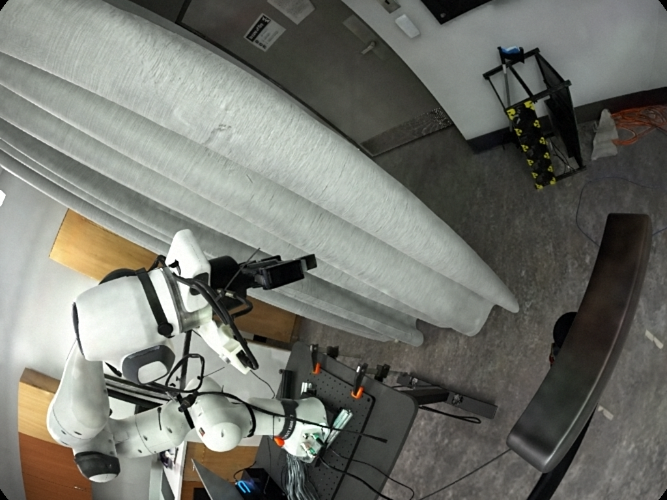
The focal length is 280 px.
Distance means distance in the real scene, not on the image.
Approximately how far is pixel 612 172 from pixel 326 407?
5.939 ft

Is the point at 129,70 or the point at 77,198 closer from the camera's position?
the point at 129,70

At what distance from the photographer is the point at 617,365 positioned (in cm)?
71.9

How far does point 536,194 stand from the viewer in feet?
4.37

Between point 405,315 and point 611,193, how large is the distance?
1.40 m

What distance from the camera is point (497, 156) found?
161.5 cm

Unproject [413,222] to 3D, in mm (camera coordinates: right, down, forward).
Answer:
(173, -60, 595)

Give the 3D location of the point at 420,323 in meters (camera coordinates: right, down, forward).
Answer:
(0.535, 0.454, 1.644)

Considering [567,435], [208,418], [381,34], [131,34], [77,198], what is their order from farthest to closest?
1. [381,34]
2. [77,198]
3. [208,418]
4. [131,34]
5. [567,435]

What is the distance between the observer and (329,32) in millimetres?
1487

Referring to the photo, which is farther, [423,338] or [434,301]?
[423,338]

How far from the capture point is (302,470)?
0.72m

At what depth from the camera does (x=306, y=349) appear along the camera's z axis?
1.02 meters

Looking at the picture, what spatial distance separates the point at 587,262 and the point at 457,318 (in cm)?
76.7

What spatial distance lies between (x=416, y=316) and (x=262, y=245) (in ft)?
2.79

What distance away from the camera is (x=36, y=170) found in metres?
0.53

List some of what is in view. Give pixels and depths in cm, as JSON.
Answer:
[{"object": "laptop", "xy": [217, 489], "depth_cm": 63.4}]

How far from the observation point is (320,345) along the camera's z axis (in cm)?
222.9
